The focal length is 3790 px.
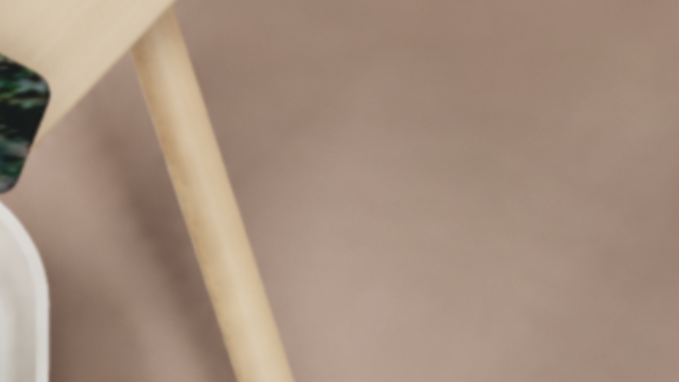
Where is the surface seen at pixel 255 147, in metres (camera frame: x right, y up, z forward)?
(-0.017, 0.009, 0.756)

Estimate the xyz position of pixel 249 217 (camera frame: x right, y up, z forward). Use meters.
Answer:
(-0.018, -0.005, 0.747)

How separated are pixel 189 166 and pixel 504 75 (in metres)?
0.105

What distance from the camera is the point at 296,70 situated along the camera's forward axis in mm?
767

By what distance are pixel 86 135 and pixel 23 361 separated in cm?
5.9

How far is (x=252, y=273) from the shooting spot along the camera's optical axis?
0.693m

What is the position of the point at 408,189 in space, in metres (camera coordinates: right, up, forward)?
(0.014, 0.000, 0.754)

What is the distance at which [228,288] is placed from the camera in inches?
27.22

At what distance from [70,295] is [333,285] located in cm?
5.1

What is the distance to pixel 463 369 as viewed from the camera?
73.3 cm

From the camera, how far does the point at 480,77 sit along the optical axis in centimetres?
77.0

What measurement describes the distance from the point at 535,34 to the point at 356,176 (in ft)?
0.170

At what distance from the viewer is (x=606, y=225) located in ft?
2.472

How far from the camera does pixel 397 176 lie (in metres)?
0.755

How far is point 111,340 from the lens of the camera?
0.729m

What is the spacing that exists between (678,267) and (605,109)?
0.128 feet

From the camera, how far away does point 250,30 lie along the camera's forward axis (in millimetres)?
771
